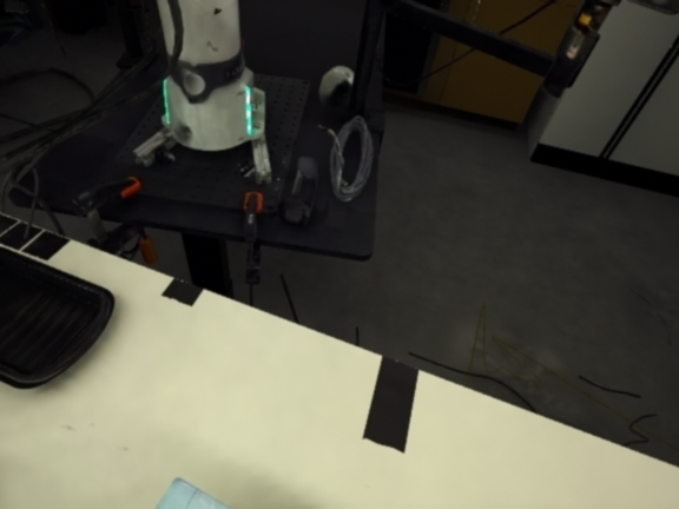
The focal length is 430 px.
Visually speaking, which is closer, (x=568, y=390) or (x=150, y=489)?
(x=150, y=489)

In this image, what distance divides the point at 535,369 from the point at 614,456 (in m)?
1.045

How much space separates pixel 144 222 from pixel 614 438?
148.5cm

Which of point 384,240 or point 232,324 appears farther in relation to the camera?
point 384,240

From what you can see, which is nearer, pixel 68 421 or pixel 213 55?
pixel 68 421

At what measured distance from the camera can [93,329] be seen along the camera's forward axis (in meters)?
0.518

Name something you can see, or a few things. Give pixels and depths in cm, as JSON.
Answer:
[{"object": "black roasting pan", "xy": [30, 341], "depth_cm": 52.7}]

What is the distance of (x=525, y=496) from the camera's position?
48.5cm

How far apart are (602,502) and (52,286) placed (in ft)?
2.417

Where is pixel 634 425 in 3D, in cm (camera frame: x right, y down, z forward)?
(92.2, 53.8, 141.1)

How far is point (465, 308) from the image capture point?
5.394 feet

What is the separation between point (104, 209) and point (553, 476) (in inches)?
28.29

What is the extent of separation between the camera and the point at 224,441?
481mm

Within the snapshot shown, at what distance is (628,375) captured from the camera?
1.534 m

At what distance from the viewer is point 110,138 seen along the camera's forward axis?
787 millimetres

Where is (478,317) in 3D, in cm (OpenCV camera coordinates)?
(50.7, 23.2, 162.2)

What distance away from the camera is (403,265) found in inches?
68.96

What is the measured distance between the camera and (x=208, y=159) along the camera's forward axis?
0.762 meters
